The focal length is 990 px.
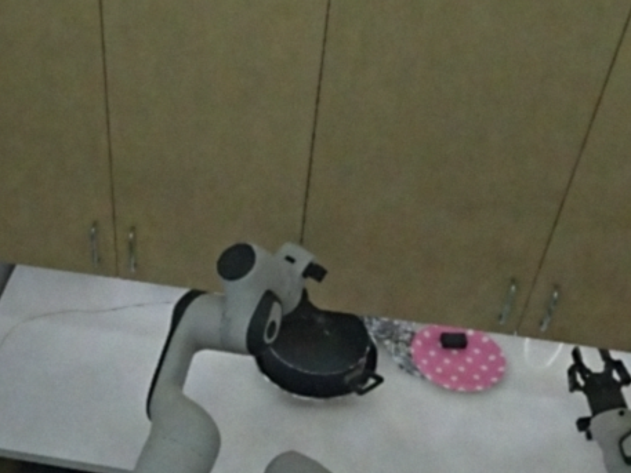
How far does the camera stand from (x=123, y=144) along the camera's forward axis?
6.070ft

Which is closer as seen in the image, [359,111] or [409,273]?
[359,111]

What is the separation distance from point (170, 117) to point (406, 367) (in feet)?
3.052

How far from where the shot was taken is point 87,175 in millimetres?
1906

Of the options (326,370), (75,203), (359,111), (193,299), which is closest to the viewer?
(193,299)

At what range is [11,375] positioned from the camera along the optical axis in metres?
2.261

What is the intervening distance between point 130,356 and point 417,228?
828 millimetres

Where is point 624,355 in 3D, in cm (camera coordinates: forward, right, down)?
(251.4, 75.2, 29.5)

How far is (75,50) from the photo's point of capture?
1.732m

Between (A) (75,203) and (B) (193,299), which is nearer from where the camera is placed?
(B) (193,299)

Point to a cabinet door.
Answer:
(460, 203)

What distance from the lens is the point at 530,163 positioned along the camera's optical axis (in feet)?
5.877

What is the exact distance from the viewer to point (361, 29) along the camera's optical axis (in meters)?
1.658

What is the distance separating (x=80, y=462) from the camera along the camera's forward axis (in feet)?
6.886

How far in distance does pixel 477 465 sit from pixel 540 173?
735 mm

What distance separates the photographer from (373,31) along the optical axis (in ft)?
5.438

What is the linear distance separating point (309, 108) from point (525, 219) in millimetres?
448

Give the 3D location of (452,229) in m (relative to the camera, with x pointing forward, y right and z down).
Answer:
(1.901, 0.252, -0.010)
